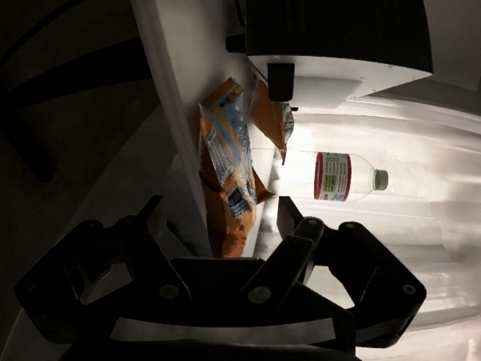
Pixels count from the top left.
fingertips to the orange snack bag near x=266, y=113 under 14 inches?
Answer:
Yes.
In the wrist-mounted camera's frame, is an up or a down shift needed to point at the spot at pixel x=192, y=72?
Answer:
Up.
Before grasping the spot at pixel x=367, y=78, what lateral and vertical alignment move is needed (inches)? Say it as you would aloud.
Answer:
Seven inches to the right and four inches up.
